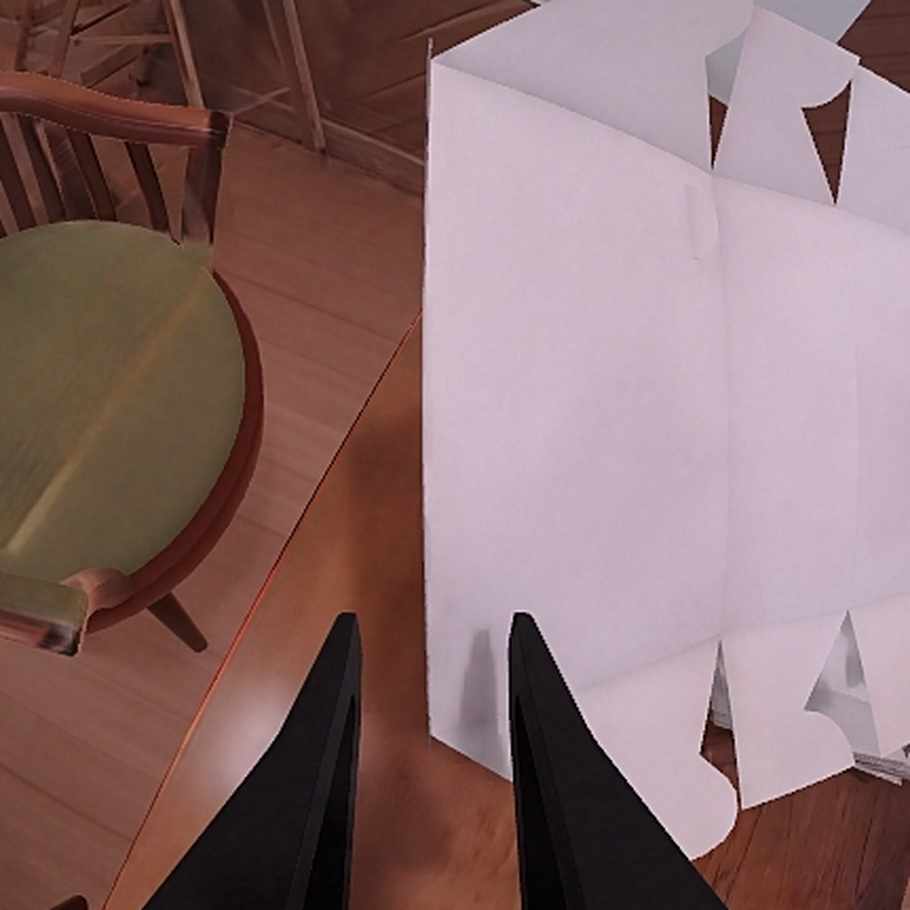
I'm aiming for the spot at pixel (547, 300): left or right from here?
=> right
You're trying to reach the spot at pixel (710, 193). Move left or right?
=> right
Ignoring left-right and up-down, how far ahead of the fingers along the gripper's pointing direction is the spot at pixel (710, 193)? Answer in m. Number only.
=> 0.134
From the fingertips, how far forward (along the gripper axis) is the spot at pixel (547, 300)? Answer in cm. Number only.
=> 7.1
